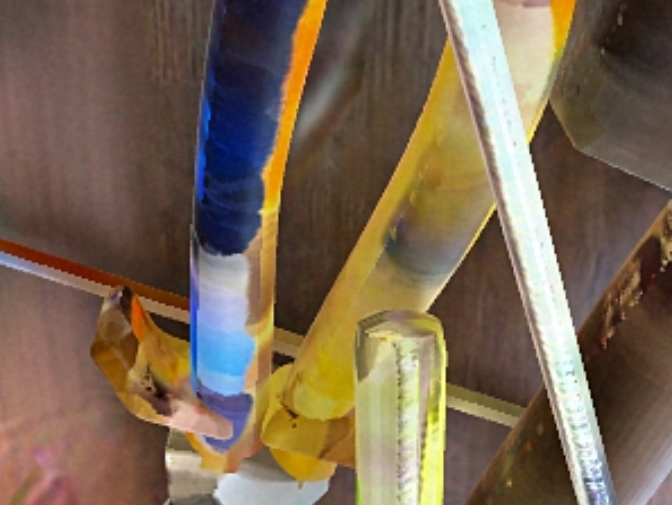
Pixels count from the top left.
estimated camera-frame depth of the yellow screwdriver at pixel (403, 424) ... 17.9 cm
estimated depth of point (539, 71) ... 15.9 cm
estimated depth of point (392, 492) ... 18.4 cm
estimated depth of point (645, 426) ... 18.4 cm
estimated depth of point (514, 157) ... 14.2 cm
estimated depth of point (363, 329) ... 17.9 cm
